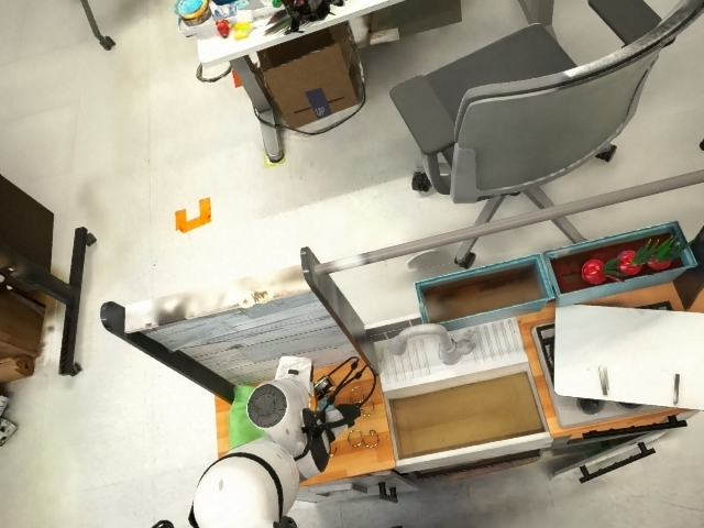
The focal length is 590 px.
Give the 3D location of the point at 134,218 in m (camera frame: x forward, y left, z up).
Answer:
(2.427, 0.894, 0.188)

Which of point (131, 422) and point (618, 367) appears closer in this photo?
point (618, 367)

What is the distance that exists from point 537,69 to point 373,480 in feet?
4.041

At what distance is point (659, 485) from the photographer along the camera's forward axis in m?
1.622

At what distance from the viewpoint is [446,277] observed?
1217 mm

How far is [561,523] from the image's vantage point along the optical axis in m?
1.637

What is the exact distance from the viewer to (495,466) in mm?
1733

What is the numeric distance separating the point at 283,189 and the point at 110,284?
773 mm

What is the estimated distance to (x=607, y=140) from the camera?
1.580 metres

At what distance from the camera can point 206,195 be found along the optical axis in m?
2.394

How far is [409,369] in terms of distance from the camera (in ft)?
4.345

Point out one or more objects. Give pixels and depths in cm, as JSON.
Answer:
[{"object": "teal planter box", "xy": [521, 278], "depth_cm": 124.1}, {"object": "radish", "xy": [660, 265], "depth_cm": 113.2}, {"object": "detached white cabinet door", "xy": [636, 362], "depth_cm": 118.1}, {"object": "faucet", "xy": [442, 334], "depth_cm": 115.0}]

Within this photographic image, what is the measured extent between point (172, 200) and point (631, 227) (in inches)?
68.27

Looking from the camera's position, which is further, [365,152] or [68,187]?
[68,187]

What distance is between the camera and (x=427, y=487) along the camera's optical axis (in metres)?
1.751

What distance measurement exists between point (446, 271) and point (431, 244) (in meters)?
1.148

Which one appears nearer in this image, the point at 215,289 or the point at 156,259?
the point at 215,289

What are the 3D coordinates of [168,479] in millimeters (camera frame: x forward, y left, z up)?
(1938, 602, -706)
